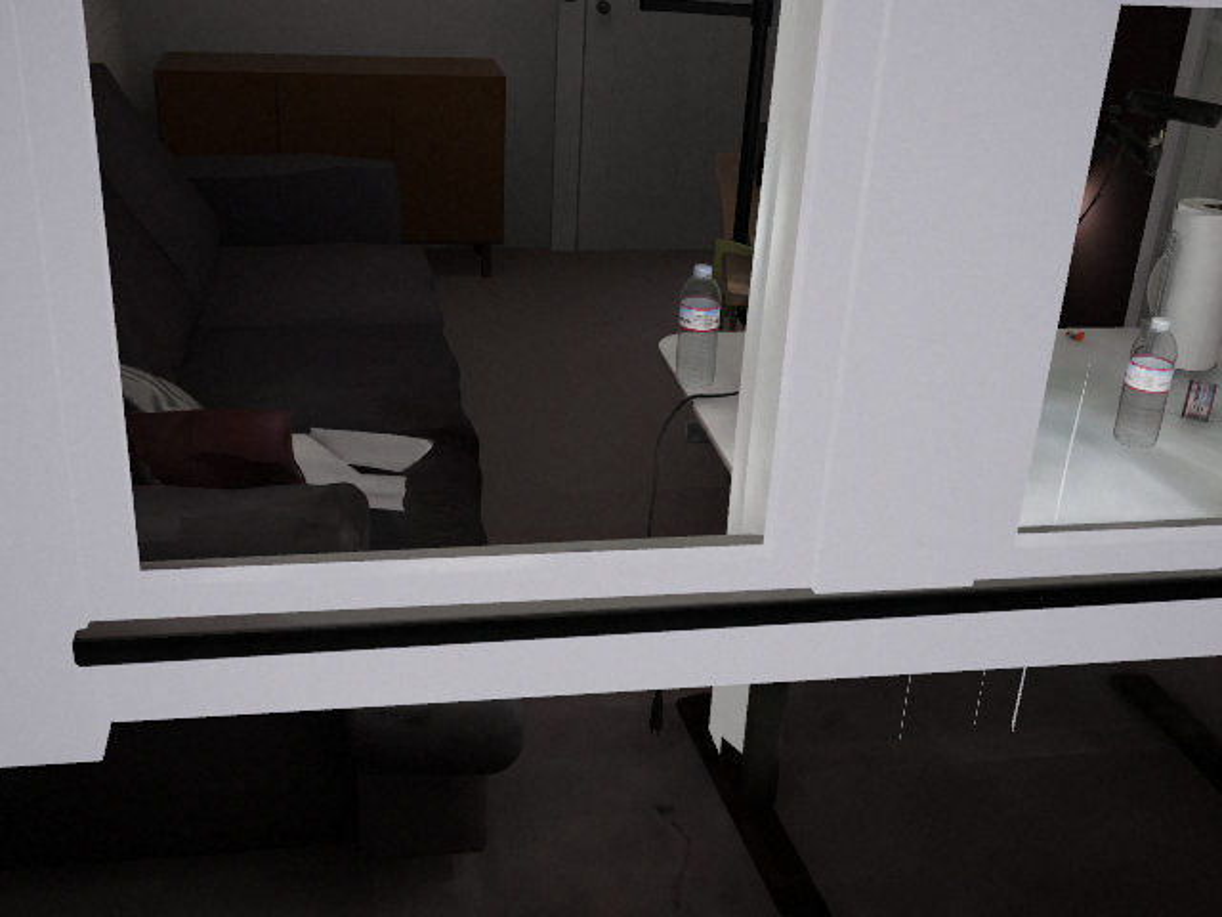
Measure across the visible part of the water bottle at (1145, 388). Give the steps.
Physical size ≈ 17.9 cm
Edges: (1133, 446), (1159, 330)
Apparent size = √((1159 - 1133)² + (446 - 330)²) = 119 px
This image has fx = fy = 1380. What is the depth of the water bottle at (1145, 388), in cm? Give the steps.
Depth = focal length × physical size / apparent size = 1380 × 17.9 / 119 = 207.6 cm
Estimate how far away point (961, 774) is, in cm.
255.2
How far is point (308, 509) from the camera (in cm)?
198.5
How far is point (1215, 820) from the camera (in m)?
2.465
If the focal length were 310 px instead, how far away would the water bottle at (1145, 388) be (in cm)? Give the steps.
Depth = focal length × physical size / apparent size = 310 × 17.9 / 119 = 46.6 cm
